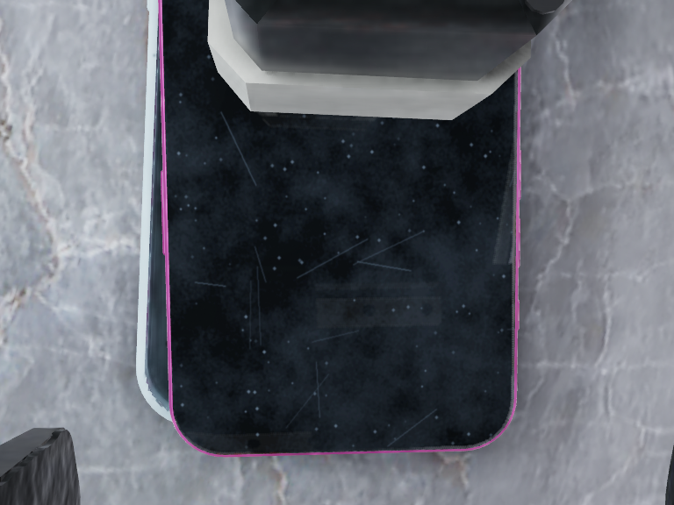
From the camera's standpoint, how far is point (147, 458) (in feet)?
0.796

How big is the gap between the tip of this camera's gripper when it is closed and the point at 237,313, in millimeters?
55

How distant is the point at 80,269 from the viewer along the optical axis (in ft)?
0.782

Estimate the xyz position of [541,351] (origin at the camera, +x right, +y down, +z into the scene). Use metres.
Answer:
(0.050, 0.024, 0.243)

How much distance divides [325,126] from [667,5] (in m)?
0.096

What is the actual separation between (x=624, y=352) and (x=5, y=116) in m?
0.158

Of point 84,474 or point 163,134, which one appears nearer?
point 163,134

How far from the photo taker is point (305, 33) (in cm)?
8.4

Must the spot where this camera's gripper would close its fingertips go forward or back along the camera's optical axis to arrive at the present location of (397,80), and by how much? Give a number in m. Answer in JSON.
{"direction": "back", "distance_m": 0.054}

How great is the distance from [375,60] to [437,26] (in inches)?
0.59

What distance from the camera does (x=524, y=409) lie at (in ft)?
0.802

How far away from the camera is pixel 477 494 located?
9.69 inches

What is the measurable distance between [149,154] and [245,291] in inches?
1.35

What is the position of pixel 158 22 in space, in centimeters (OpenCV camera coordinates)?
(-3.6, -4.6, 20.2)

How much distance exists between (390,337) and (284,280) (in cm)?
2.4

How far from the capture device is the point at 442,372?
0.673 feet

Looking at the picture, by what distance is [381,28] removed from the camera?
0.266ft

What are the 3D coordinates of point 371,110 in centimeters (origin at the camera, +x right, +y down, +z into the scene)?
(0.4, -1.7, 12.1)

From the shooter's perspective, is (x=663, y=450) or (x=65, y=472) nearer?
(x=65, y=472)

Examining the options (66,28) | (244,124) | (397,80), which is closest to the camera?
(397,80)

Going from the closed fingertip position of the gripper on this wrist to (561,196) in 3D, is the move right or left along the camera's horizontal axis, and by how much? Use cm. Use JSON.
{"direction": "right", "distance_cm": 4.8}

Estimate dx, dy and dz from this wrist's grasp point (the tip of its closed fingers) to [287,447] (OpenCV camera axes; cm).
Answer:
(-1.6, 0.7, 4.7)

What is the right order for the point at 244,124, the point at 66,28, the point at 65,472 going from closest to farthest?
the point at 65,472 → the point at 244,124 → the point at 66,28

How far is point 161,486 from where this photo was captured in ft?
0.799

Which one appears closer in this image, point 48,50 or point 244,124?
point 244,124

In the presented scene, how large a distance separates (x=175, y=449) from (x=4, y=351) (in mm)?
47

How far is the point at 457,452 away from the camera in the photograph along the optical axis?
0.245m
